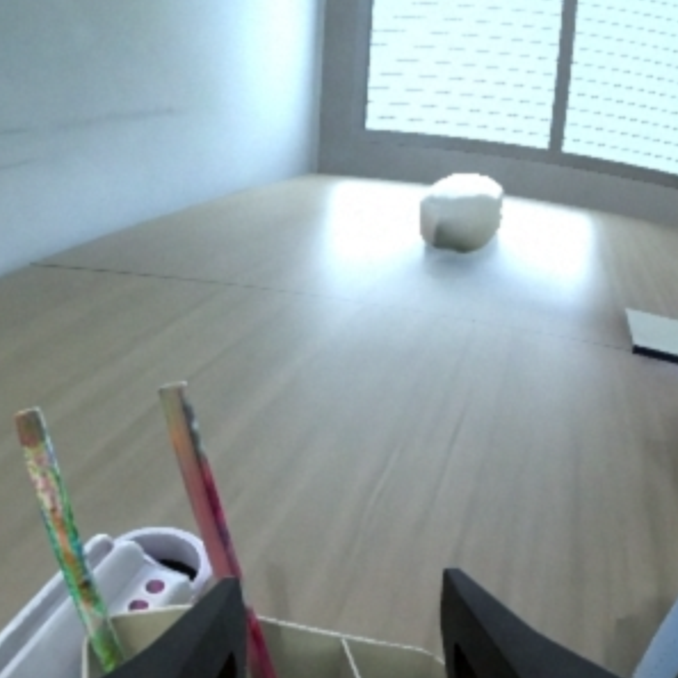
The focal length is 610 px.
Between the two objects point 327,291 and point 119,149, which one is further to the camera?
point 119,149

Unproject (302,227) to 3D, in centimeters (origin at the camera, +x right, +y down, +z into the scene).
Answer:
(-7.1, -21.6, 116.1)

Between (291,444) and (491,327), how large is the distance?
1.114 feet

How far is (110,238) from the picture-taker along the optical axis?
107.4 centimetres

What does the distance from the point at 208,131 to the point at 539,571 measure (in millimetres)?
1329

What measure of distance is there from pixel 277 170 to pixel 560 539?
162.0cm

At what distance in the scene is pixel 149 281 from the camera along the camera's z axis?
0.818 meters

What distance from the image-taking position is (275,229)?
1.136m

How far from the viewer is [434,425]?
1.574 feet

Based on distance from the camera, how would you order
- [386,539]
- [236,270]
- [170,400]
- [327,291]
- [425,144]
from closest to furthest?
[170,400] < [386,539] < [327,291] < [236,270] < [425,144]

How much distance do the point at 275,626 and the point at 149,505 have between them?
23.6cm

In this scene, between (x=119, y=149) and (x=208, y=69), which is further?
(x=208, y=69)

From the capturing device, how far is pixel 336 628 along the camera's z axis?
0.284m

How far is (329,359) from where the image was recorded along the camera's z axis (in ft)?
1.941

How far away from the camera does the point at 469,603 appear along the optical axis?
0.086 meters

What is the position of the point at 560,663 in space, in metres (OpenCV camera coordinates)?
(0.027, 0.039, 0.063)

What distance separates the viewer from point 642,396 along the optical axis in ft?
1.793

